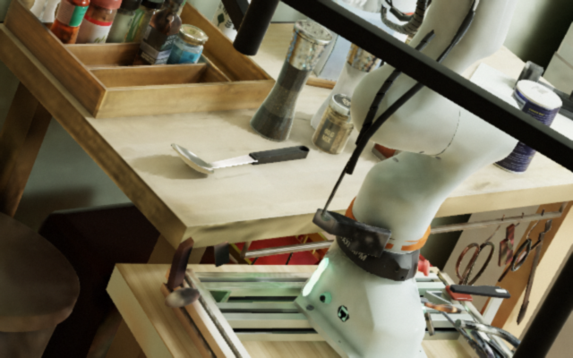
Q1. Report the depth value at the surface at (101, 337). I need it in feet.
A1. 9.2 feet

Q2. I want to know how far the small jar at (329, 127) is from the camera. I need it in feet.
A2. 8.9 feet

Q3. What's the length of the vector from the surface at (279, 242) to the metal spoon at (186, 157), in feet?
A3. 2.5 feet

